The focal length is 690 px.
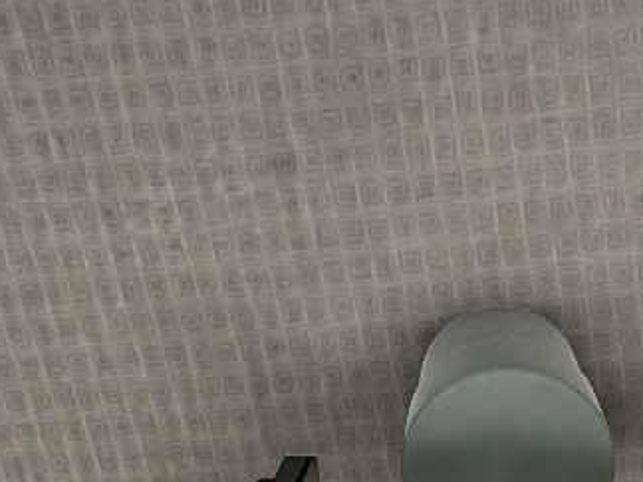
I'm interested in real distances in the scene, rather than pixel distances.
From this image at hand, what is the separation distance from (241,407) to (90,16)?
0.403 ft

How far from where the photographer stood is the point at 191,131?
21.5cm

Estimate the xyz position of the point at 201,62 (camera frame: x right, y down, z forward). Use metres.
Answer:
(-0.032, -0.050, 0.210)

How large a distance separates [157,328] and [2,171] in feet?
0.208

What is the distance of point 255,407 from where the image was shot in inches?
9.03

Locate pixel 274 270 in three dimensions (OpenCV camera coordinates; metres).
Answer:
(-0.012, 0.009, 0.218)

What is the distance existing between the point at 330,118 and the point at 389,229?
0.119ft

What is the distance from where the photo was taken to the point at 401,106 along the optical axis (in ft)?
0.656

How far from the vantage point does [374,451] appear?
8.83 inches

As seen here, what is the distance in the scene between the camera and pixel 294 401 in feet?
0.742

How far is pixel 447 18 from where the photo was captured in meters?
0.192

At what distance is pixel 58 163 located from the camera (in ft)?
0.739

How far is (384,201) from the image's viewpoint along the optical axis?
20.7 centimetres

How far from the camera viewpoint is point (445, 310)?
8.25 inches

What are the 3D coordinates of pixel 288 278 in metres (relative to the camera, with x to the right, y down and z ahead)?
(-0.008, 0.012, 0.218)
